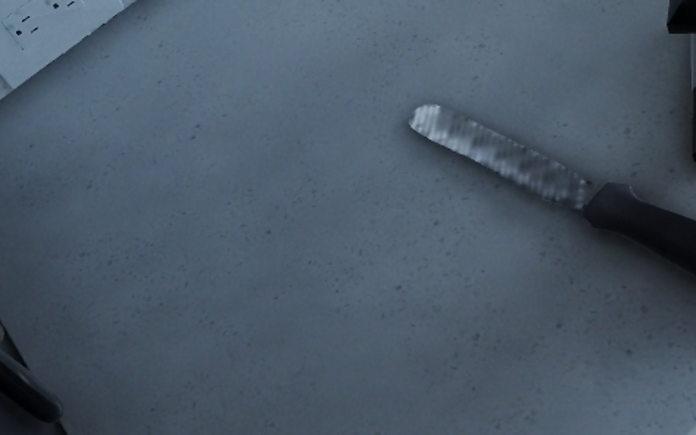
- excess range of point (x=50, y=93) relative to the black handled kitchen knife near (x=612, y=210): 28.9 cm.
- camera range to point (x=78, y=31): 85.8 cm.
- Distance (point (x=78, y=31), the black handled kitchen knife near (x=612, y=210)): 52.8 cm.
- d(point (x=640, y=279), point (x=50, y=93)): 54.1 cm.
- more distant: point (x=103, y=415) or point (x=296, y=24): Point (x=296, y=24).
